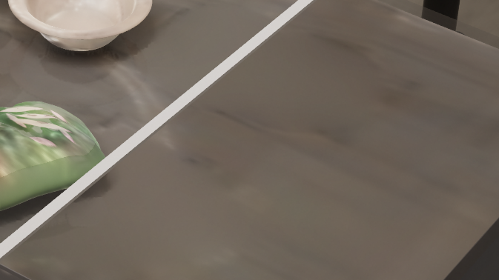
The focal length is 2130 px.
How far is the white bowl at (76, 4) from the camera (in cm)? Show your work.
Actual size: about 14.9 cm
Opposite edges: (9, 4), (151, 4)
Apparent size = 151 - 9 = 142 px
Depth = focal length * actual size / apparent size = 2130 * 14.9 / 142 = 223.5 cm
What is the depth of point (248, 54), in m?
1.057
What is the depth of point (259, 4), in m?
2.325
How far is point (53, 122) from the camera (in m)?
2.049
